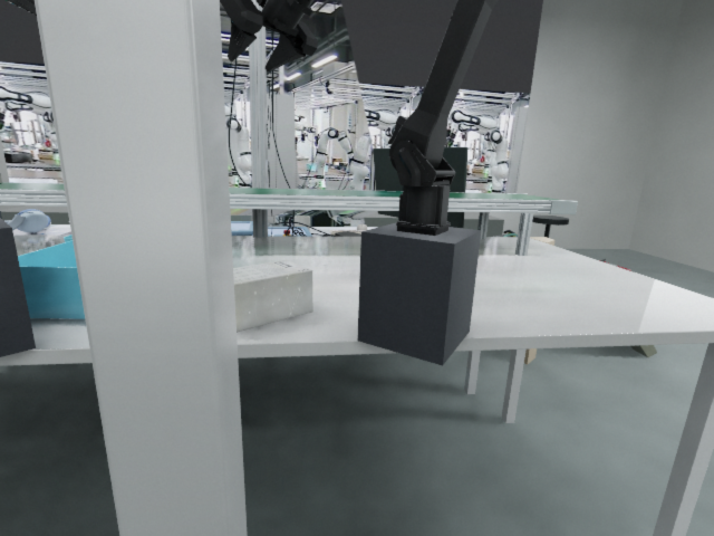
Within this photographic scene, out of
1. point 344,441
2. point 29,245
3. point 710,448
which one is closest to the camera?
point 710,448

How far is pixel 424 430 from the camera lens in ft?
5.217

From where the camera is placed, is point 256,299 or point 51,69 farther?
point 256,299

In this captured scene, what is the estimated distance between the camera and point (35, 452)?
4.602ft

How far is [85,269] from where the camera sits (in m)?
0.298

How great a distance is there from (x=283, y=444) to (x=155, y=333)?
4.348 feet

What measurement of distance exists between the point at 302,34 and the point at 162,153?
538mm

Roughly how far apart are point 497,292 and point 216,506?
2.335 ft

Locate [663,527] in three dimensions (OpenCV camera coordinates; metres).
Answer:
(0.724, 0.613, 0.919)

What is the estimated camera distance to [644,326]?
71.8 cm

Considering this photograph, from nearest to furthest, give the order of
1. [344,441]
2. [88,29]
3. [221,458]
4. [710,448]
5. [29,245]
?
[88,29], [221,458], [710,448], [29,245], [344,441]

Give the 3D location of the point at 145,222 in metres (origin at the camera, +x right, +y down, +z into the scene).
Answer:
(-0.160, -0.034, 0.294)

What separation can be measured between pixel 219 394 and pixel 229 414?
5.4cm

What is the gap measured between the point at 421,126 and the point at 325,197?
62.3 centimetres

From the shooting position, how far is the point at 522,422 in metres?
1.660

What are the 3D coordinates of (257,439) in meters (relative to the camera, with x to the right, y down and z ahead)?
(-0.387, 0.664, 1.508)

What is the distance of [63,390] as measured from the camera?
1779 mm

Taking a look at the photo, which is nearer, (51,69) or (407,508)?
(51,69)

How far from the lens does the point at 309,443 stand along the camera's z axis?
149.3 centimetres

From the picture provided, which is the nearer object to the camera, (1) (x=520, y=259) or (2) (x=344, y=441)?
(1) (x=520, y=259)

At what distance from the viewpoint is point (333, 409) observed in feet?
5.602

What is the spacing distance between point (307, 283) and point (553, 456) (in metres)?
1.323

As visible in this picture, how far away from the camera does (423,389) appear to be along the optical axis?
1.884 m
